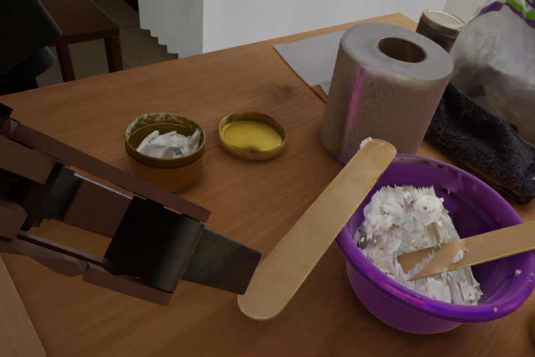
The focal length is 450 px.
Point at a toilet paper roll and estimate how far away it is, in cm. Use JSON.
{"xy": [410, 68], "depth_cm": 38.6}
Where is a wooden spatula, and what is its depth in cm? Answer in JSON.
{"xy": [372, 156], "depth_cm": 35.9}
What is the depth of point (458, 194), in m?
0.378
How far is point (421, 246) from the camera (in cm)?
34.5
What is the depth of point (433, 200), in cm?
33.6
